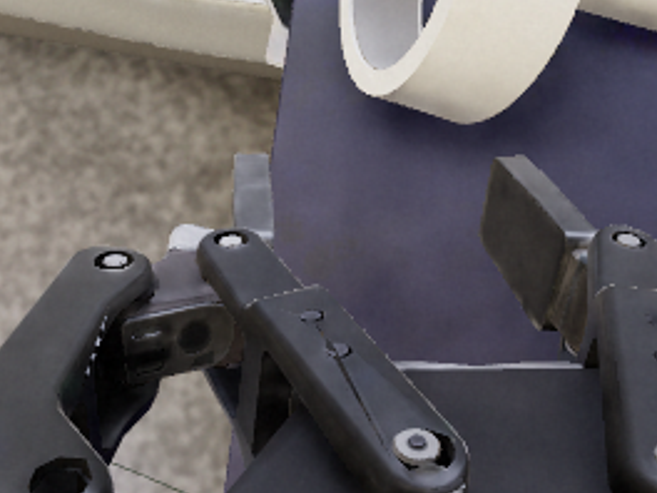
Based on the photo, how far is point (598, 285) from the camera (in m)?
0.12

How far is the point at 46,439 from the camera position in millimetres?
78

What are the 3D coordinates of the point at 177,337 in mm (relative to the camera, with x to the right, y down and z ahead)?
(-24, 14, 116)

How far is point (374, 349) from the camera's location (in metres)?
0.09

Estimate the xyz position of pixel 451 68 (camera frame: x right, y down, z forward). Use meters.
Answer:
(0.030, -0.045, 0.191)

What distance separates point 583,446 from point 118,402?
0.07 m

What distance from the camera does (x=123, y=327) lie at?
0.11m

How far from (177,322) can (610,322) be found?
61 millimetres

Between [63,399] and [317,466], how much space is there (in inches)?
1.26

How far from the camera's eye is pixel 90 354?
9.7cm

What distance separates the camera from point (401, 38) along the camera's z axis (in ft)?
0.80

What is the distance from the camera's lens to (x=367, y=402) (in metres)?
0.08

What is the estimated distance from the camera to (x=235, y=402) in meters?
0.12

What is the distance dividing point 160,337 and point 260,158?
55 millimetres

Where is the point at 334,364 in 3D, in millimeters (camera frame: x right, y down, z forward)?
(0, 14, 88)

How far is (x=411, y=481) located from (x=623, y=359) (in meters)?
0.04

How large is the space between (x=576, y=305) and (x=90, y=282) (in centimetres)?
8.3

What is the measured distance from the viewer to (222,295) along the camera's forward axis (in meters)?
0.11
